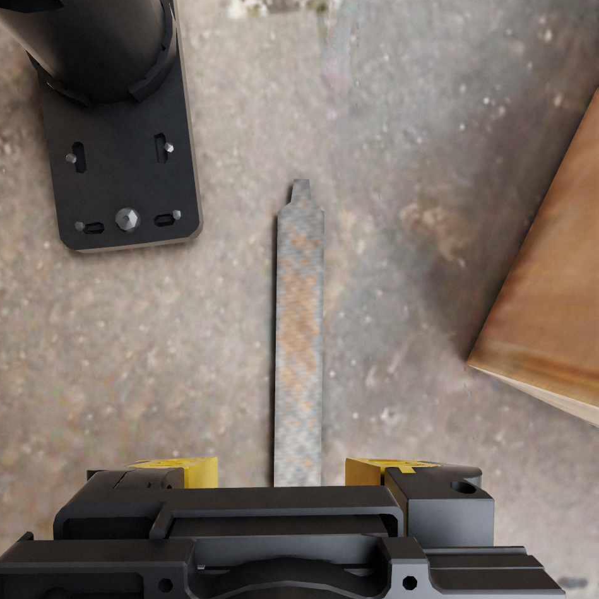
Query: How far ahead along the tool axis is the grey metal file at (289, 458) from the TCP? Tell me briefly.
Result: 40 mm along the approach axis.
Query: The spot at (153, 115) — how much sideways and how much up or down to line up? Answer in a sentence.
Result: Move the gripper 62 mm to the left and 166 mm up.
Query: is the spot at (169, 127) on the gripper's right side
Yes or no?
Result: no
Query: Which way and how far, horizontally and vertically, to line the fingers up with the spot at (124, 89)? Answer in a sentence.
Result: The offset is 73 mm to the left and 173 mm up.
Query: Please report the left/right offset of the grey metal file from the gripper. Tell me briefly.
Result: From here, 5 mm to the right.
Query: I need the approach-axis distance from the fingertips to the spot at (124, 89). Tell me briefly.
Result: Looks like 20 mm.
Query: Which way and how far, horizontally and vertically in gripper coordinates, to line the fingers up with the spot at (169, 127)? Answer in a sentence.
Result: Aligning the claw with the spot at (169, 127) in the gripper's frame takes 54 mm to the left and 159 mm up.
